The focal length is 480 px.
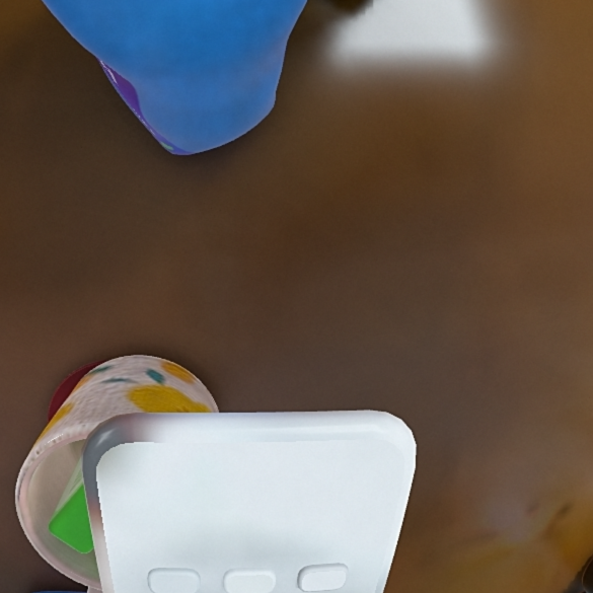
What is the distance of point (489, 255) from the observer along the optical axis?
289 mm

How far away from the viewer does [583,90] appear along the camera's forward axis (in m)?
0.282

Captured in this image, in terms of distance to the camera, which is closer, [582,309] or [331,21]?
[331,21]

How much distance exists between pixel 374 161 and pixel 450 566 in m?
0.313

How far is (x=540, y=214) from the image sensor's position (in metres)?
0.291

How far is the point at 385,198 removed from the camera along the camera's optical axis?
0.271 meters

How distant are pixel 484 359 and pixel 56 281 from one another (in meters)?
0.272

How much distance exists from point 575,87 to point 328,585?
34.8 cm

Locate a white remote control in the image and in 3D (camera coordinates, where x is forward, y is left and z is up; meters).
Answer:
(210,543), at (0.063, 0.012, -0.036)

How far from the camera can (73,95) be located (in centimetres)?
23.0

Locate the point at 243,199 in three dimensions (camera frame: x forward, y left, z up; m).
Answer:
(0.258, 0.028, 0.054)

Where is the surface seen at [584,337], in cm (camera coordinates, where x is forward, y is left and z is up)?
(31.6, -21.8, -2.3)

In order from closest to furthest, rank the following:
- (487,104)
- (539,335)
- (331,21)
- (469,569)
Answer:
1. (331,21)
2. (487,104)
3. (539,335)
4. (469,569)

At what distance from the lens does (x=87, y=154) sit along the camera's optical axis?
23.8 cm

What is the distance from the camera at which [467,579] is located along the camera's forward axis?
1.132 feet

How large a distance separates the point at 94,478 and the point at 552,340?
0.330 meters

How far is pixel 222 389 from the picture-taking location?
10.85 inches

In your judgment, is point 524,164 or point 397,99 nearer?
point 397,99
